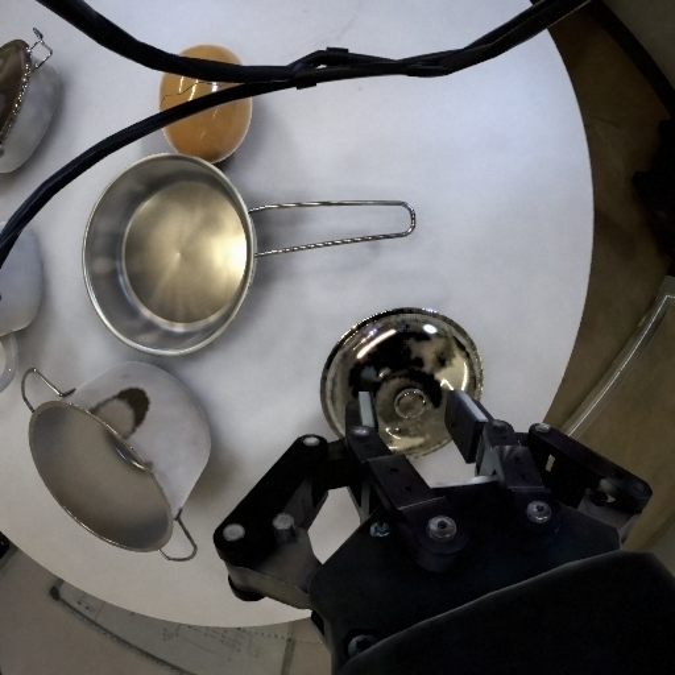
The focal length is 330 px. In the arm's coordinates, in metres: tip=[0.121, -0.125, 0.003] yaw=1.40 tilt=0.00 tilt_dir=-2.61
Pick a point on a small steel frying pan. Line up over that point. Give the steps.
Small steel frying pan: at (174, 247)
Going straight down, the gripper lands at: (406, 402)
Error right in the image ≈ -0.123 m
Error up in the image ≈ 0.083 m
Image right, in the arm's axes = (cos(yaw), sin(yaw)) = (cos(1.40), sin(1.40)) = (0.170, 0.985)
Image up, in the arm's axes = (-sin(yaw), cos(yaw)) = (-0.985, 0.170)
Move = error right · image right + error up · image up = -0.123 · (0.170, 0.985) + 0.083 · (-0.985, 0.170) = (-0.103, -0.107) m
Goal = tip + move = (0.121, -0.125) + (-0.103, -0.107) = (0.018, -0.232) m
Distance to move = √((-0.103)² + (-0.107)²) = 0.149 m
Lined up before the move (within 0.02 m)? 0.149 ≥ 0.02, so no
